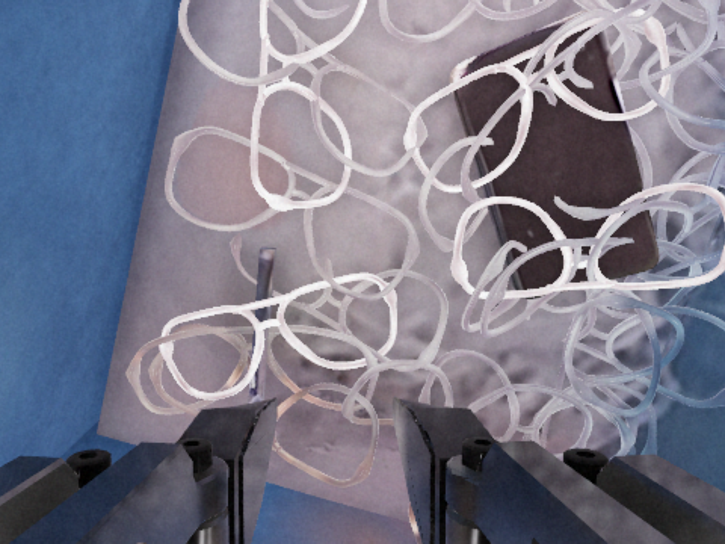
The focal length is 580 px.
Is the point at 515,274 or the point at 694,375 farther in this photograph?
the point at 694,375

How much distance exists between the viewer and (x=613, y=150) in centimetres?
30.2

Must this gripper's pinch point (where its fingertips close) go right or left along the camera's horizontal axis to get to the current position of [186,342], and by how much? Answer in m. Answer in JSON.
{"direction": "left", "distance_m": 0.105}

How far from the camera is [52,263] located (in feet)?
0.982

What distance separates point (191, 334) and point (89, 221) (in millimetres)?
90

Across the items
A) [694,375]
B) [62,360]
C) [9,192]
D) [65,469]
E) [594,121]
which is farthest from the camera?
[694,375]

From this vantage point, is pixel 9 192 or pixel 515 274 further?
pixel 515 274

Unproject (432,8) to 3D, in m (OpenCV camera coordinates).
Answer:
(0.036, -0.137, 0.306)

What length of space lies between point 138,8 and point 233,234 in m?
0.134

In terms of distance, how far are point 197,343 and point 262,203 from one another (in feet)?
0.333

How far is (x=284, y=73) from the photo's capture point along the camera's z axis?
292mm

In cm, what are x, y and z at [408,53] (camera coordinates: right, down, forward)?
(2.4, -11.5, 31.0)

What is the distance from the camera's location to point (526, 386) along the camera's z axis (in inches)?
12.59

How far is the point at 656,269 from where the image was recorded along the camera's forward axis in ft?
1.160

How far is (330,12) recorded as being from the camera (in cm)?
30.9

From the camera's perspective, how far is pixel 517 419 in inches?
13.27

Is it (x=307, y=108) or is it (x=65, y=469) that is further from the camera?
(x=307, y=108)

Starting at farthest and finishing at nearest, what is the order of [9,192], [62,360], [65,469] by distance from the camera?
[62,360] > [9,192] > [65,469]

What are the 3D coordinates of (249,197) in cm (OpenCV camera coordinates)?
(-6.5, -4.3, 33.5)

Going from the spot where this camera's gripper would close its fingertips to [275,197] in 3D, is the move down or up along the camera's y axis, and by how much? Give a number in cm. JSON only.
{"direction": "up", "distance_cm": 7.2}

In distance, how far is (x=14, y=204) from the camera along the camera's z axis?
0.252m

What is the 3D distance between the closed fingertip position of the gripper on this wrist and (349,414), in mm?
165

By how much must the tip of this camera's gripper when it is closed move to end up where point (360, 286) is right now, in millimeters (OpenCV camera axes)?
(6, -27, 178)

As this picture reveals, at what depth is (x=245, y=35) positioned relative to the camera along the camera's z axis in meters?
0.323

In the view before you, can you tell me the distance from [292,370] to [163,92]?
0.666 ft

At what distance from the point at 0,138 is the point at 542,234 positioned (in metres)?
0.256

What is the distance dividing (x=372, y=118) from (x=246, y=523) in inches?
10.07
